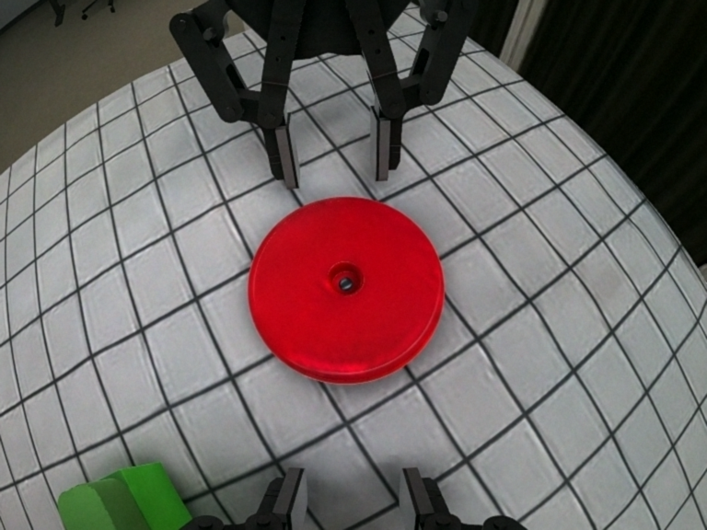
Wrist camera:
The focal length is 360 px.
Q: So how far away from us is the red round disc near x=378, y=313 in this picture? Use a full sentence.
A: The red round disc near x=378, y=313 lies at roughly 16.2 centimeters from the camera.
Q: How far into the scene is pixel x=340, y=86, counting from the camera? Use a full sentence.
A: The z-distance from the camera to pixel x=340, y=86 is 24.2 centimeters.
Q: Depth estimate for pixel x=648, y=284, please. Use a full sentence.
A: Pixel x=648, y=284 lies at roughly 18.0 centimeters from the camera.
